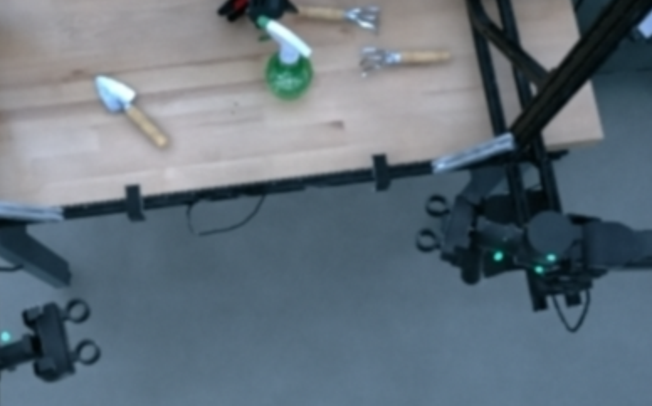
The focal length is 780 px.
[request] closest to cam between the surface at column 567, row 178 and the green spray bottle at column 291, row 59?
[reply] The green spray bottle at column 291, row 59.
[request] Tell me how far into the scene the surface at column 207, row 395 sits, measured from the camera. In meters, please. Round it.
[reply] 2.1 m.
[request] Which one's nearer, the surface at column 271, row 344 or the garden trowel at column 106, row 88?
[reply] The garden trowel at column 106, row 88.
